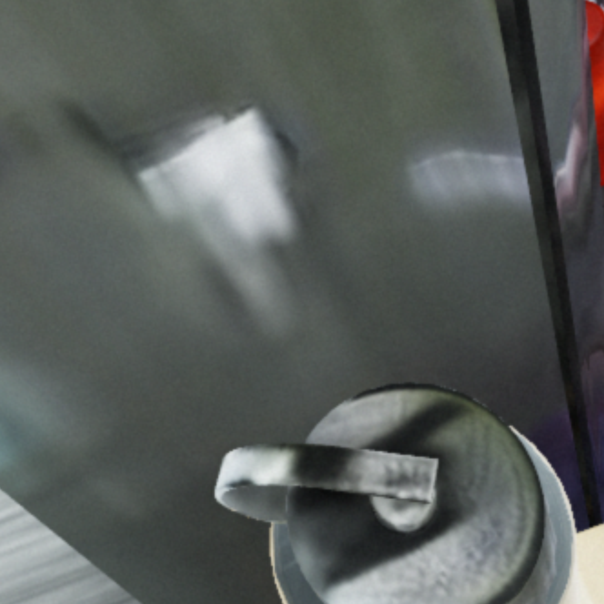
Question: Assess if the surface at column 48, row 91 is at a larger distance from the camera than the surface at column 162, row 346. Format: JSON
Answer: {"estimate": false}

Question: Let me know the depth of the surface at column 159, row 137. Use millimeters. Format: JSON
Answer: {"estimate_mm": 661}

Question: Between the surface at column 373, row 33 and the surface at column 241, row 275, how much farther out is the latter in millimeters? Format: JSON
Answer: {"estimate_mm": 134}

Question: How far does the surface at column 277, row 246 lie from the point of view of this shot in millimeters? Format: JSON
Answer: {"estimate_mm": 769}

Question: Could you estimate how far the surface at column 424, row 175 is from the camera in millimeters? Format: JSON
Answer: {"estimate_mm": 756}

